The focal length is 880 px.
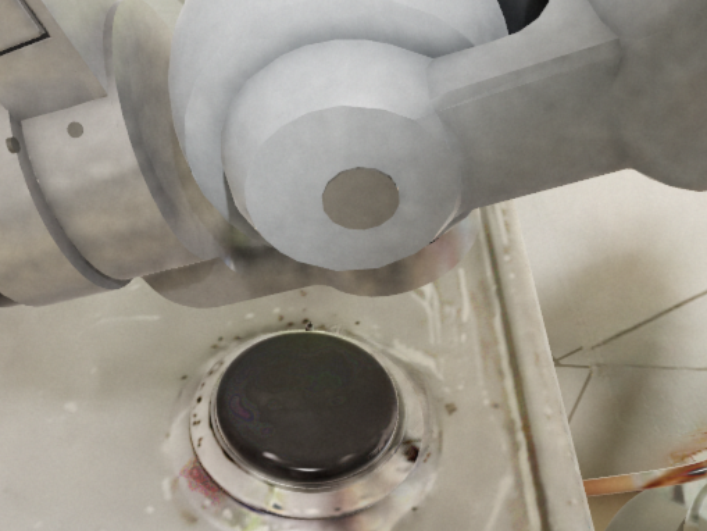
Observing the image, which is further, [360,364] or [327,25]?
[360,364]

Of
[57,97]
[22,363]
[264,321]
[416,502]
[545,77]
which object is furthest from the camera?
[264,321]

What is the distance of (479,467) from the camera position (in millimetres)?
460

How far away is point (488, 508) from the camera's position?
442 millimetres

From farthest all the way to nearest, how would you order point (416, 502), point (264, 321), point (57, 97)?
point (264, 321) → point (416, 502) → point (57, 97)

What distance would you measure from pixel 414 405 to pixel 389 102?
0.29 meters

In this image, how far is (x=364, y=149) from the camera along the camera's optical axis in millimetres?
205

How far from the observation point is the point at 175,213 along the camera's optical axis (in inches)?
9.48

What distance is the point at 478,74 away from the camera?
0.20 metres

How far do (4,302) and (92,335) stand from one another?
0.25 meters

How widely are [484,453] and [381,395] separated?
6.8 centimetres

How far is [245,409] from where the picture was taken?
1.428 feet

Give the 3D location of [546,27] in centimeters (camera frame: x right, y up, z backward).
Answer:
(4.5, 5.5, -20.5)

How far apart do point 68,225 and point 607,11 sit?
142 mm

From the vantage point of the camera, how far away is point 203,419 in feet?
1.47

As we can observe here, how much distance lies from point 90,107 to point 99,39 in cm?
1.7

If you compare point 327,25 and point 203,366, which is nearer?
point 327,25

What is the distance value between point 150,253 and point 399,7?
9.4cm

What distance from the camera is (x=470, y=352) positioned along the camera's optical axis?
0.52 m

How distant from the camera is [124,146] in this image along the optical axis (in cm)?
22.2

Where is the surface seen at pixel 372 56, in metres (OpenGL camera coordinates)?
(0.005, 0.047, -0.203)

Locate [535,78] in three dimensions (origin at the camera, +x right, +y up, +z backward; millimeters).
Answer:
(41, 42, -199)
